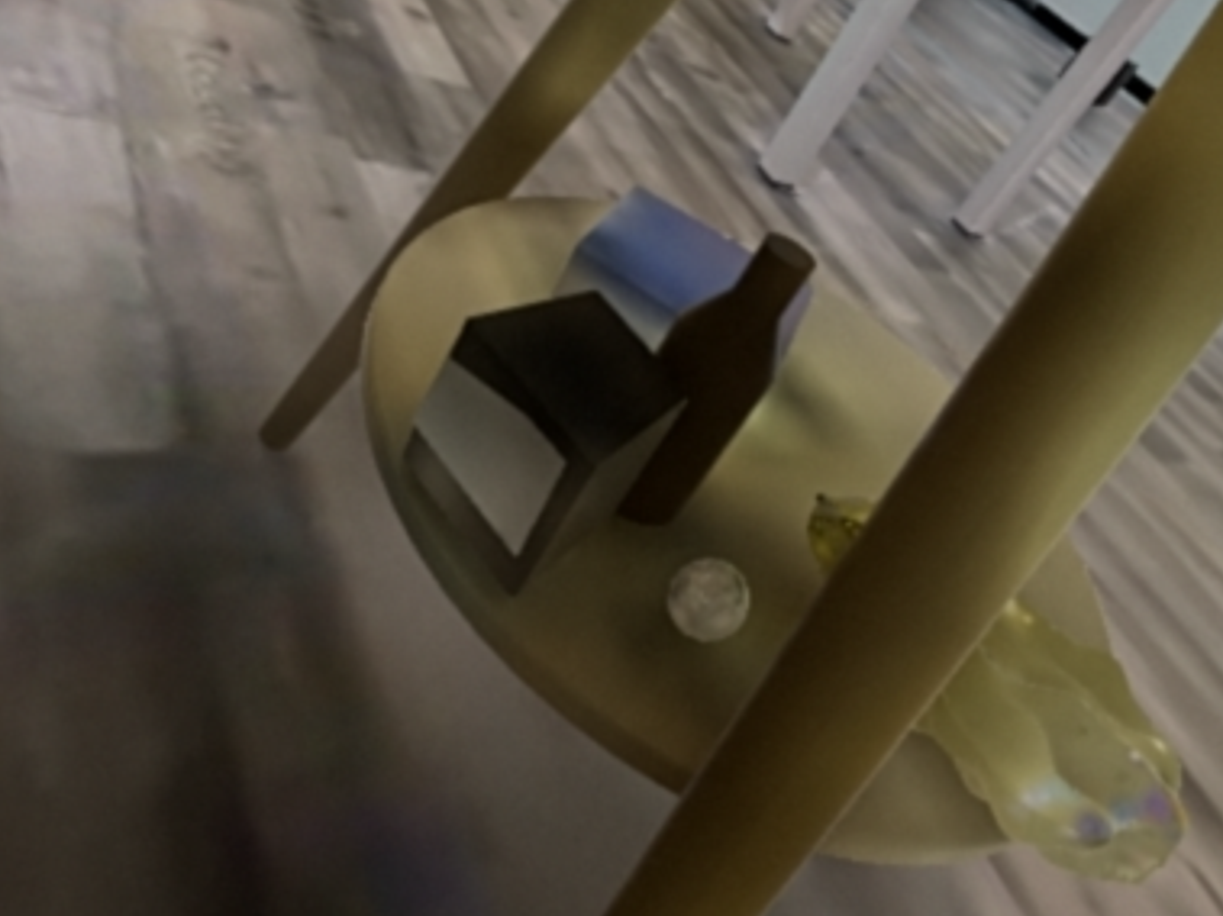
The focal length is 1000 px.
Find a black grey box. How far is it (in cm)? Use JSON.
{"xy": [550, 446], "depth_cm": 29.5}
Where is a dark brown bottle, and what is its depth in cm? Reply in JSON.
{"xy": [724, 375], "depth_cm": 33.7}
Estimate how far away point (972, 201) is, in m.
1.820
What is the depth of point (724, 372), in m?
0.337
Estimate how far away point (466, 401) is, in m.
0.314
